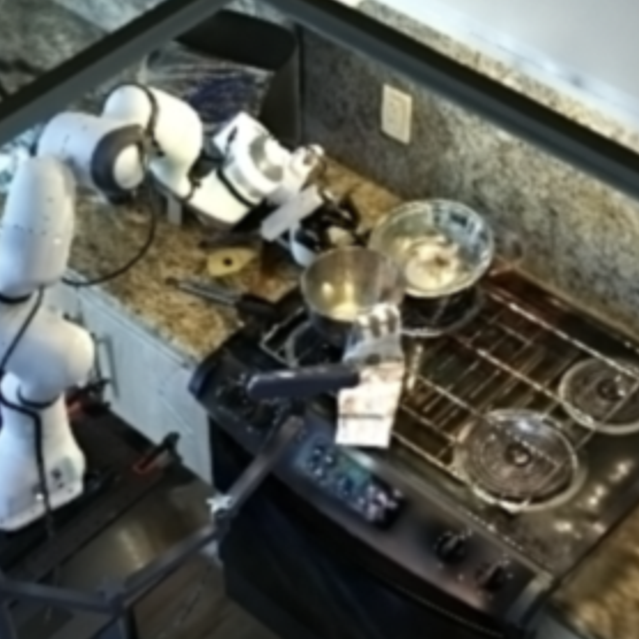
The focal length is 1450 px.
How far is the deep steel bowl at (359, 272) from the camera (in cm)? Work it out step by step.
True size: about 20.4 cm
Edges: (308, 316), (395, 259)
Size in the image = sqrt((395 - 308)^2 + (316 - 259)^2) = 104 px
Distance from the camera = focal length * true size / size in the image = 1450 * 20.4 / 104 = 284.4 cm
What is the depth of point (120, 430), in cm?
273.5
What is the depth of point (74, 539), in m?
2.56
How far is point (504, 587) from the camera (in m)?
2.45
